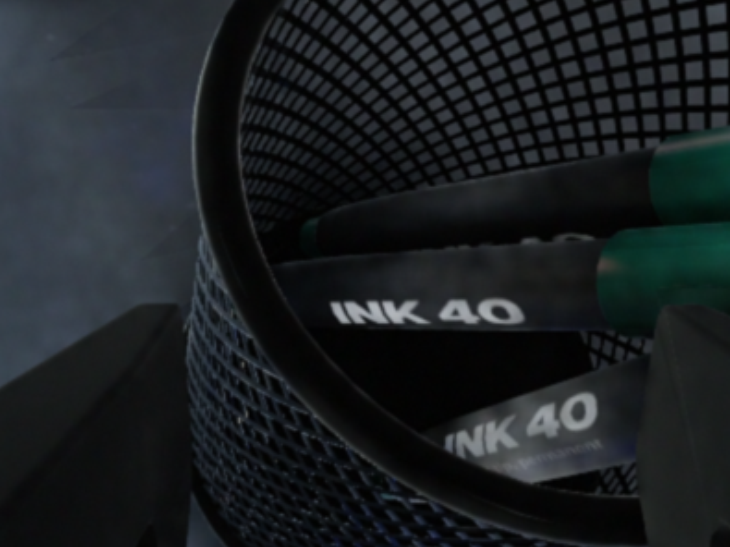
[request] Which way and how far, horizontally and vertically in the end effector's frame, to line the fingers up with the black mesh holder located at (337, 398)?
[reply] left 0.5 centimeters; down 2.1 centimeters
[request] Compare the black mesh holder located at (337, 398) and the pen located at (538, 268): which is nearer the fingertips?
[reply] the black mesh holder
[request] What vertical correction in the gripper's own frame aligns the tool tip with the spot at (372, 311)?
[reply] down 5.0 centimeters
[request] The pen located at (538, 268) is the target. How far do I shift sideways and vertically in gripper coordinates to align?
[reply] right 2.2 centimeters; down 3.1 centimeters
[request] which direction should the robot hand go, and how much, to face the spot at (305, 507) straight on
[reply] left 1.1 centimeters; down 9.4 centimeters
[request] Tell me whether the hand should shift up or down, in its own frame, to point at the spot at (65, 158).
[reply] down
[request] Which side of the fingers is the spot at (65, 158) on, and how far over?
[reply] left 6.0 centimeters
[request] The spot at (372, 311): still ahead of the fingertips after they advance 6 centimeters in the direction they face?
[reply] yes
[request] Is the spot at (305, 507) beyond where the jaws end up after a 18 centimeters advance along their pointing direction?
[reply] no
